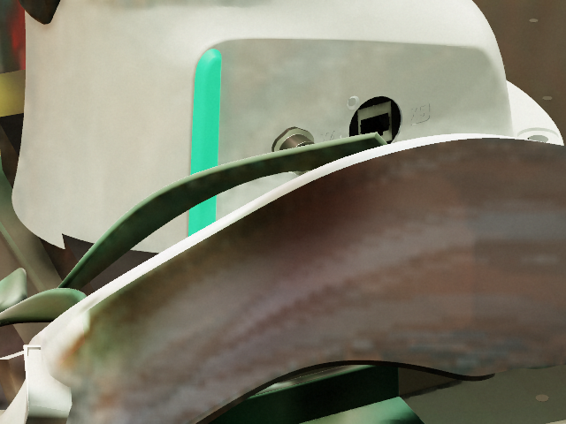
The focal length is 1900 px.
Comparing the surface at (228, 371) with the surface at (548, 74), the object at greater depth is the surface at (548, 74).
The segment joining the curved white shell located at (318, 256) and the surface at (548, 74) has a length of 23.4 inches.
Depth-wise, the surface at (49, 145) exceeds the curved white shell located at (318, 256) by 10.8 inches.
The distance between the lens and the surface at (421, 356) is 21.4 inches.
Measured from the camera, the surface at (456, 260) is 18.8 inches away.
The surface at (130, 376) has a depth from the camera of 17.7 inches.
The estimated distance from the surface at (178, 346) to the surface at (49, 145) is 11.4 inches.
